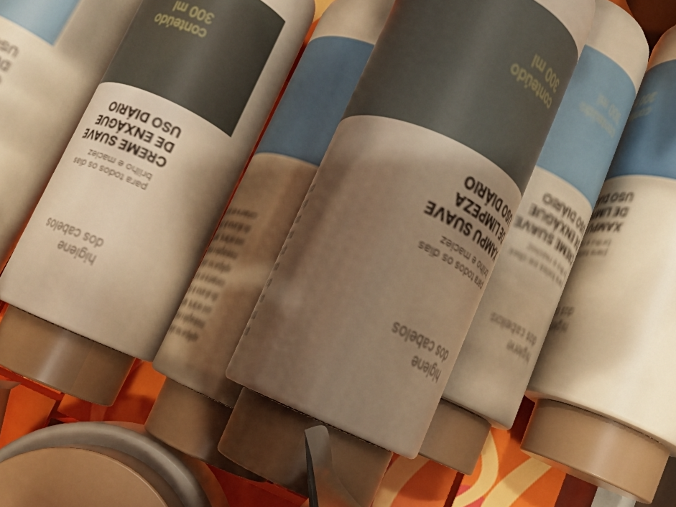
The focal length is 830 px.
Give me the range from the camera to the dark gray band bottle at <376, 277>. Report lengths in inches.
~8.2 inches
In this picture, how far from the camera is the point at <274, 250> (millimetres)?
~261 millimetres
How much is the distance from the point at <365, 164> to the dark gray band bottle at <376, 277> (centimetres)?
~3.1 centimetres
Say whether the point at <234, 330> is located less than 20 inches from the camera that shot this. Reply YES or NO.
YES
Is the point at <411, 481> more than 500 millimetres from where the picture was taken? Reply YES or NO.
NO
